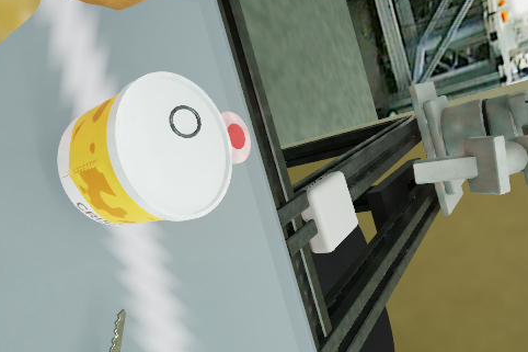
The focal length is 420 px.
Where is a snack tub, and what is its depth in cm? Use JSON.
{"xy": [152, 135], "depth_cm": 17.8}
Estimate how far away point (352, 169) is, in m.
0.453
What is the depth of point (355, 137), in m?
0.800
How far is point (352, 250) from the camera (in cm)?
101.1
